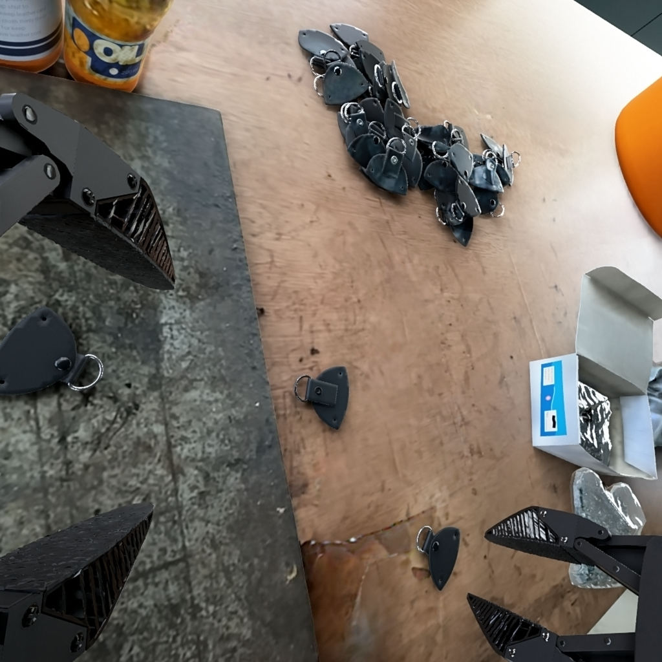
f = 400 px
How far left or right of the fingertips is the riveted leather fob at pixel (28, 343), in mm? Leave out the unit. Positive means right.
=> -93
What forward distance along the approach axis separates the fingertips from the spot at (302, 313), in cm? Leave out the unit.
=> 13.3
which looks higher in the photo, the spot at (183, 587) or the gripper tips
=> the gripper tips
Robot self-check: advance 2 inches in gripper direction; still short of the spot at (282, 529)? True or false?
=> true
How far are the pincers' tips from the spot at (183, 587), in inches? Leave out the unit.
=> 5.0
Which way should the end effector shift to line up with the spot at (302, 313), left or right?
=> right
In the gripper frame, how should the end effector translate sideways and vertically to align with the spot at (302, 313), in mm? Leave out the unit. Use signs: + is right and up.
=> 41, 68
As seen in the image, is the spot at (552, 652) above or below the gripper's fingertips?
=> below
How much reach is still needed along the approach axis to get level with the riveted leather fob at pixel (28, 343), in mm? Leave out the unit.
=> 11
